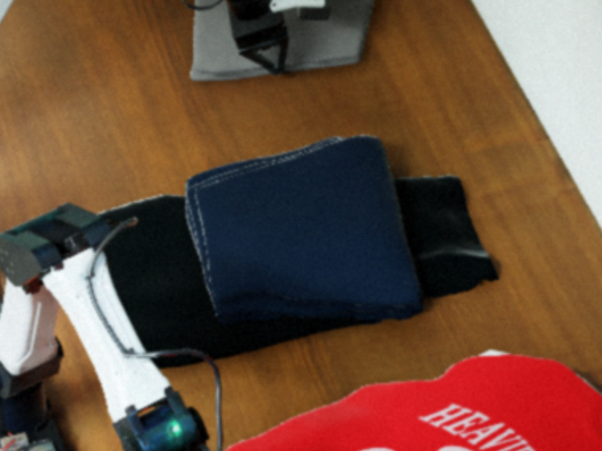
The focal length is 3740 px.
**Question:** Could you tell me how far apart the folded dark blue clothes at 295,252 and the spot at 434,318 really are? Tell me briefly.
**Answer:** Somewhere around 0.19 m.

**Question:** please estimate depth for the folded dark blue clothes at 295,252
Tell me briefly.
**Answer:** 4.55 m or so.

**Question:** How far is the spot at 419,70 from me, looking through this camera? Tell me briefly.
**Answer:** Approximately 4.89 m.

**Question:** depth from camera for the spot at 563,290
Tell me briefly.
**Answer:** Depth: 4.56 m.

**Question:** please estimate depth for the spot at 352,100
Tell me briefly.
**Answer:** That's 4.85 m.

